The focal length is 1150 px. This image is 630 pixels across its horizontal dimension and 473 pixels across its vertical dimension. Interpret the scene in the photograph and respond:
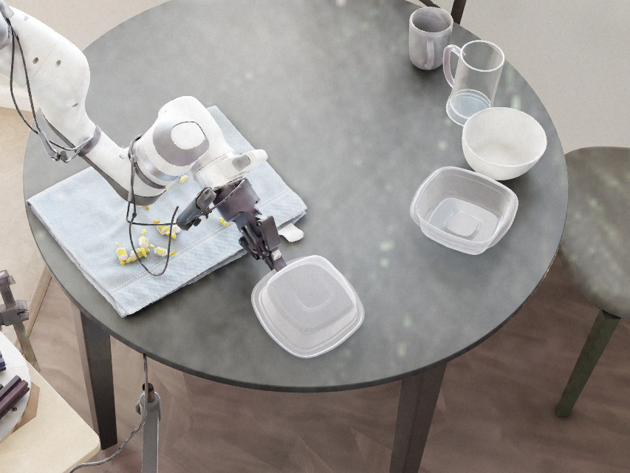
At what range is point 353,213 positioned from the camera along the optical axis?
219.3cm

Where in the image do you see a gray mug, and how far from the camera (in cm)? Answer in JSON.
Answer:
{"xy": [439, 24], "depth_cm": 243.6}

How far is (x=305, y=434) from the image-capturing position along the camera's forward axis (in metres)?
2.728

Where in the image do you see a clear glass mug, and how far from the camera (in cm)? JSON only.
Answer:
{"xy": [480, 82], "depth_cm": 225.5}

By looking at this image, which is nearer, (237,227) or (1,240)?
(237,227)

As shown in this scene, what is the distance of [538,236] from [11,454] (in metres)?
1.031

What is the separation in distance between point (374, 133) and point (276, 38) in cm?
33.9

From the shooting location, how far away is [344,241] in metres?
2.151

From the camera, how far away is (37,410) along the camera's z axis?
1871 mm

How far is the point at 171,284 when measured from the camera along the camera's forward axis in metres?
2.054

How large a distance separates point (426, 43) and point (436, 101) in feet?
0.398

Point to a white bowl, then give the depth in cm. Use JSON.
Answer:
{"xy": [515, 146], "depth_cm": 230.2}

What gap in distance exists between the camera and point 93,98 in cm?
234.5

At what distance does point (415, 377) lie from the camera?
2.150 metres

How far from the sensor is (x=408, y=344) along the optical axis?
2.016 metres

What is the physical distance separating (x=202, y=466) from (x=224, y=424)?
0.119m

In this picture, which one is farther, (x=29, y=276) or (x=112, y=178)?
(x=29, y=276)

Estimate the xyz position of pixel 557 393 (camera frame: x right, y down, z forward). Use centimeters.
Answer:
(59.3, 38.4, 283.0)

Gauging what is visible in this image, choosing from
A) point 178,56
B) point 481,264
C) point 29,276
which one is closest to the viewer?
point 481,264

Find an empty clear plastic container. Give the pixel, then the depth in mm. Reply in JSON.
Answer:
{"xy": [459, 225], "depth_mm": 2188}

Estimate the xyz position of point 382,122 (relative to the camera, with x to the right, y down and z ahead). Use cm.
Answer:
(13.7, -23.2, 234.9)
